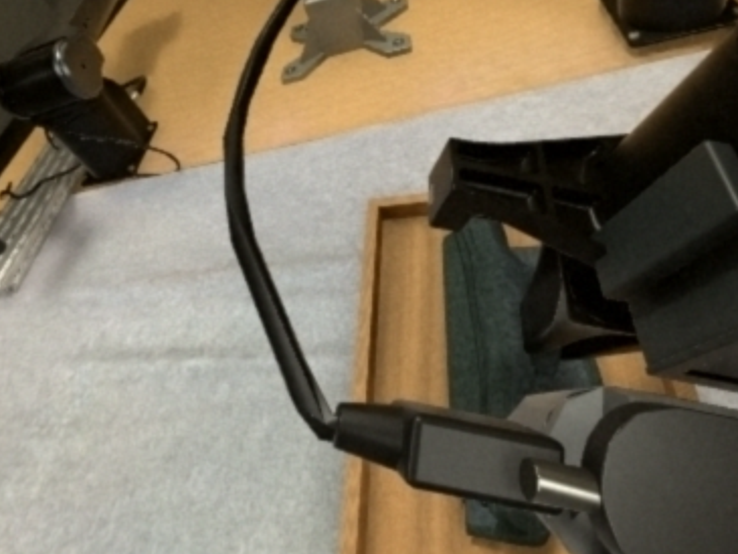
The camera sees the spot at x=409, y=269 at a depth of 33.6 centimeters.
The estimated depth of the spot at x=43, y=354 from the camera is 39.1 centimeters.
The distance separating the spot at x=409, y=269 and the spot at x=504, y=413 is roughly 14.2 centimeters.
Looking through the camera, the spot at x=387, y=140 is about 41.5 centimeters away.
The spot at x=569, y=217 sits 13.9 centimeters from the camera.
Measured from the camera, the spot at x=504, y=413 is 21.0 centimeters away.
